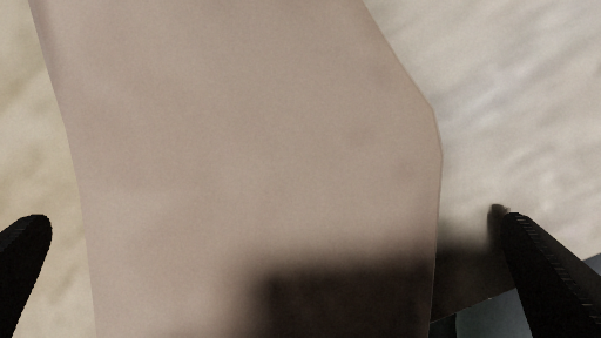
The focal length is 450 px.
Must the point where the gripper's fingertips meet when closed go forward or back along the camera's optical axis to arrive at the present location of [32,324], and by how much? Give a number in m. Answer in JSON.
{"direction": "forward", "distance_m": 0.046}

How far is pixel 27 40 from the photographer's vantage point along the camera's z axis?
118 mm

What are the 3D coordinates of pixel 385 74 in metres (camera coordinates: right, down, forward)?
(0.014, -0.016, 0.075)

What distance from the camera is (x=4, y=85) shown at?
0.122 meters

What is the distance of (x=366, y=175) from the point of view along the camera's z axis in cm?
7.5

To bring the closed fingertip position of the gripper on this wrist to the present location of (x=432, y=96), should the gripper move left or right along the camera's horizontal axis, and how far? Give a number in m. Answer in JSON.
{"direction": "right", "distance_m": 0.034}

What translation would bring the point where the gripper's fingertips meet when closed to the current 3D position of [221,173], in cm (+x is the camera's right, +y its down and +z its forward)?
(-0.6, -0.5, -3.1)

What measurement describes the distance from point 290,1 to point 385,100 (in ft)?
0.075

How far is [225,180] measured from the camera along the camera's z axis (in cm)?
6.4

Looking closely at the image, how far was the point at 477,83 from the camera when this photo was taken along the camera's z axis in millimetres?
97

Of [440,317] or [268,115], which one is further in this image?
[440,317]

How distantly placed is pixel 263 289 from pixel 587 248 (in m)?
0.076

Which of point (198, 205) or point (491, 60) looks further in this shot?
point (491, 60)

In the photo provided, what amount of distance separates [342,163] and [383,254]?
2.0cm

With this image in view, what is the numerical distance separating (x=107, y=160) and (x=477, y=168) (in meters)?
0.078

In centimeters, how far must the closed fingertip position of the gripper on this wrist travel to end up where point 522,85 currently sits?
5.7

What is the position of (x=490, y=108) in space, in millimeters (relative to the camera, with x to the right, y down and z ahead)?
(41, -13, 98)

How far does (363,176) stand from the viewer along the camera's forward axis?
75 mm

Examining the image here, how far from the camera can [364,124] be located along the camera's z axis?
7.3cm

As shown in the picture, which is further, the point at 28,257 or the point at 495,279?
the point at 495,279

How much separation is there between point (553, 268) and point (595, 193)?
38 millimetres

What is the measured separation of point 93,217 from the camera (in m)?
0.064

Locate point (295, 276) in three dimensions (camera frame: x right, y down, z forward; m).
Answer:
(-0.001, 0.018, 0.073)

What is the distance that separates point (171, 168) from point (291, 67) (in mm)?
22

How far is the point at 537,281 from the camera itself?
7.5 centimetres
